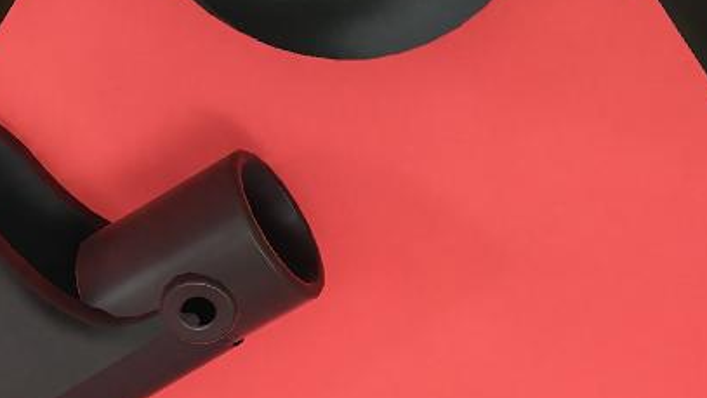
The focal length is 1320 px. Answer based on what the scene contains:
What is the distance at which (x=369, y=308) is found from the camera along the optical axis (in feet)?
0.601

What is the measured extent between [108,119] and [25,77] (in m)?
0.012

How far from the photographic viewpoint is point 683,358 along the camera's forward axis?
0.188 m

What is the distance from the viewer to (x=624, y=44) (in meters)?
0.165

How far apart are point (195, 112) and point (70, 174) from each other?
1.9 cm

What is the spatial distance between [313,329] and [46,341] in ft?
0.141

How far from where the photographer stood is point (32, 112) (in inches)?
6.62

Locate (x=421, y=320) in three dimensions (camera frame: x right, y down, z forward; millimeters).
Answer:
(9, 17, 184)

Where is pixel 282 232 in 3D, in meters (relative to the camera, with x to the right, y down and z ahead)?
(-0.009, 0.004, 0.170)

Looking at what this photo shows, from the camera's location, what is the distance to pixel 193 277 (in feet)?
0.502

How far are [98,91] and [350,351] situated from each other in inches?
2.04

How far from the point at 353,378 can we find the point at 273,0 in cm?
7.2

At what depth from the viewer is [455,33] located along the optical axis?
164mm

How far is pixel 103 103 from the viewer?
0.550 ft

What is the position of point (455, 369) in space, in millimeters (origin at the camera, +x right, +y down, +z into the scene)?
(15, 24, 188)

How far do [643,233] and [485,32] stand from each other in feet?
0.121

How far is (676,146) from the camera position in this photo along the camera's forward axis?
0.564 ft

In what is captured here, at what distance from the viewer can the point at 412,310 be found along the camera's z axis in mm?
183
